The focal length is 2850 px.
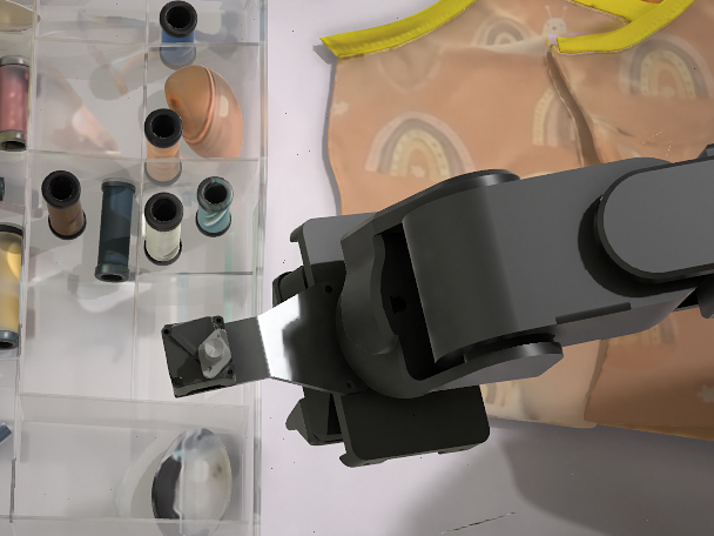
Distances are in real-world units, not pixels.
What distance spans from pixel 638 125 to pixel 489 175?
345 millimetres

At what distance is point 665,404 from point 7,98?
13.92 inches

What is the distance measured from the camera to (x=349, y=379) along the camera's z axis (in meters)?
1.15

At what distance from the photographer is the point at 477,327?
1.07 m

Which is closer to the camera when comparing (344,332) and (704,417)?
(344,332)

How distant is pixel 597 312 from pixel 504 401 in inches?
12.36

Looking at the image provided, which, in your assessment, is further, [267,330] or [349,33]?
[349,33]

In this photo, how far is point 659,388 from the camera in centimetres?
137.6

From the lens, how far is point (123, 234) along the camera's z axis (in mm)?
1382

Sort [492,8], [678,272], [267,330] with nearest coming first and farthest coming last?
[678,272]
[267,330]
[492,8]

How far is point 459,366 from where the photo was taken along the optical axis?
1.08 meters

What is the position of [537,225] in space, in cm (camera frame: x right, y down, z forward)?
(6.8, -1.6, 107.4)

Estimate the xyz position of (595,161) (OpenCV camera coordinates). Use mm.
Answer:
(117, -52, 1401)

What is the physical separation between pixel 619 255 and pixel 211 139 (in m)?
0.38

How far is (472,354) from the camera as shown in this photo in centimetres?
108.2

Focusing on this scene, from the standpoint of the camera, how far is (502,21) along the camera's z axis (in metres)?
1.44

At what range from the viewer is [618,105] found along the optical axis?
4.666ft
